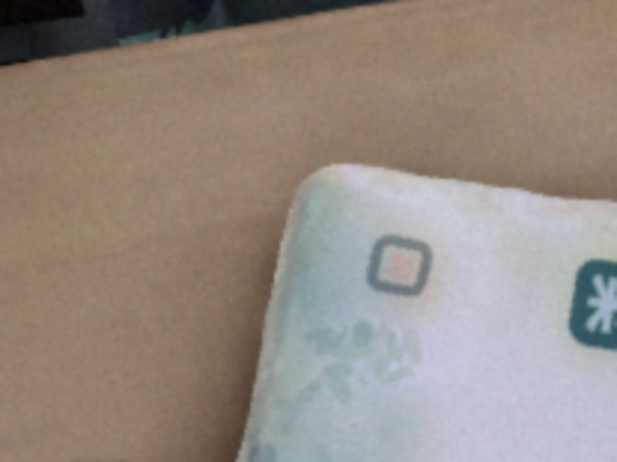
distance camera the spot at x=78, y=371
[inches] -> 12.4 in
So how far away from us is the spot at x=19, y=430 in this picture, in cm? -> 31.1 cm
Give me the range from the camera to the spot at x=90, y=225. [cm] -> 32.6 cm
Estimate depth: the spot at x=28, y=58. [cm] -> 34.1 cm
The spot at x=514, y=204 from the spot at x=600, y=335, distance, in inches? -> 1.3 in
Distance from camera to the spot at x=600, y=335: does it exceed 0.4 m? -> no
